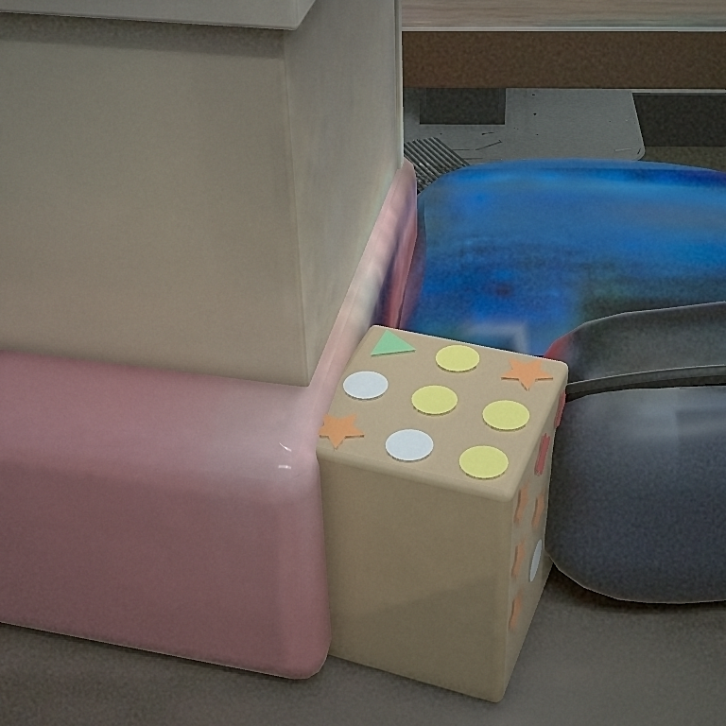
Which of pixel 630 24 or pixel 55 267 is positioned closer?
pixel 55 267

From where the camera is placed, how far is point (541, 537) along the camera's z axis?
0.334m

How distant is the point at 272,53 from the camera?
25.9 cm

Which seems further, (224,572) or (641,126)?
(641,126)

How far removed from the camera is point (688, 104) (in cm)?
221.1

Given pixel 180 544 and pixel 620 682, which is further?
pixel 620 682

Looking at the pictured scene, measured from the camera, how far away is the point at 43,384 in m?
0.315

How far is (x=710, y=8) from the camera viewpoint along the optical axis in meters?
0.478

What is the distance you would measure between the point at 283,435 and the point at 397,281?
10.8 cm

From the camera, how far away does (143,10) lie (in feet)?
0.834

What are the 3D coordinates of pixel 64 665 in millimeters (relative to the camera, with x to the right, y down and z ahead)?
(-82, 83, 343)

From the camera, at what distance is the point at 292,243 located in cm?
28.6

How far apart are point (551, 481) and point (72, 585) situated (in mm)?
129

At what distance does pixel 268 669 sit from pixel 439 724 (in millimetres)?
46

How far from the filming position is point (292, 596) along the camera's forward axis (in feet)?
1.017

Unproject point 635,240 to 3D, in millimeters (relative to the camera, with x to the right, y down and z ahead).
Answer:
(88, -39, 404)

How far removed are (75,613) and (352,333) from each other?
106 millimetres
